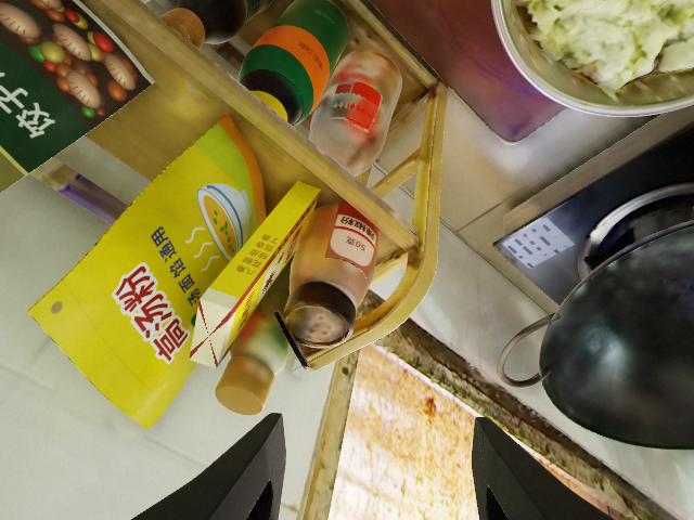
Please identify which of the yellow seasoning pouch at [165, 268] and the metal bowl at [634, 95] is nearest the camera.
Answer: the yellow seasoning pouch
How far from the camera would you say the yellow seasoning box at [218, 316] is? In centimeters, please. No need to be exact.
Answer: 28 cm
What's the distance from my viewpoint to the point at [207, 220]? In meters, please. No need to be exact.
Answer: 0.31 m
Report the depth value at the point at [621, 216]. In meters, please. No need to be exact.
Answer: 0.56 m
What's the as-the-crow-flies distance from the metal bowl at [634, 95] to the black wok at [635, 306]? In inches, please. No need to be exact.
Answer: 10 in
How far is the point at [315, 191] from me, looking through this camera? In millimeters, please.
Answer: 359 mm
